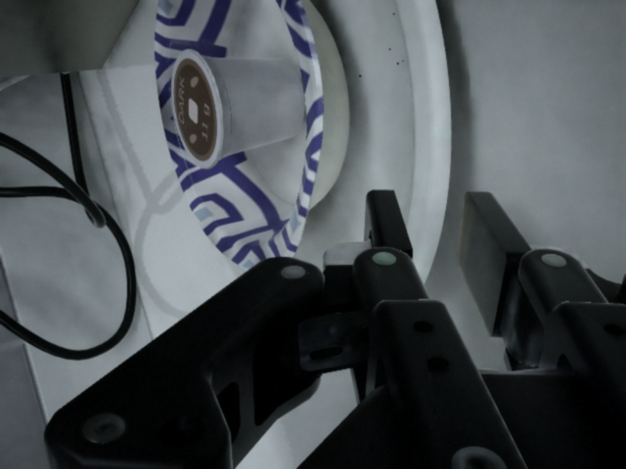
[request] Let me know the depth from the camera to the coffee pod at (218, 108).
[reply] 9.7 in
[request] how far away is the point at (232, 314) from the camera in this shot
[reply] 4.2 in
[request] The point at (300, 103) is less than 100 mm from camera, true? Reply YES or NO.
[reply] NO
